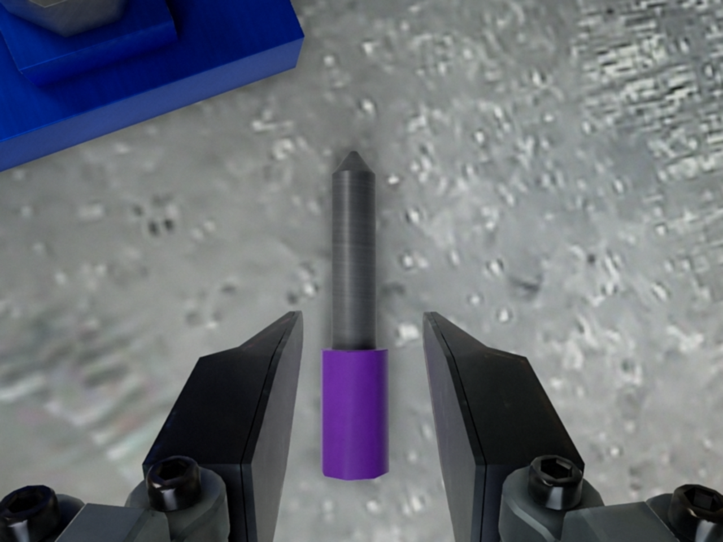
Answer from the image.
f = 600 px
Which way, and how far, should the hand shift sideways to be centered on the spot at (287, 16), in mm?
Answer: 18 mm to the left
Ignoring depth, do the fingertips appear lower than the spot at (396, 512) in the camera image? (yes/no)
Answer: no
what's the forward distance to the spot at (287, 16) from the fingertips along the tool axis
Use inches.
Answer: 1.5 in
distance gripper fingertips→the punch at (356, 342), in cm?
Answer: 2.7 cm
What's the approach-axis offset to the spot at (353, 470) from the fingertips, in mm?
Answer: 7 mm
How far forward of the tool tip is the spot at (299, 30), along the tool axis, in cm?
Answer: 3.7 cm
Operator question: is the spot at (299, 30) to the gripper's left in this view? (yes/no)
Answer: yes
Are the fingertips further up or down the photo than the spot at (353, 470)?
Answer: up
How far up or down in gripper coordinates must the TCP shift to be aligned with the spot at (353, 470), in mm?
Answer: 43 mm down
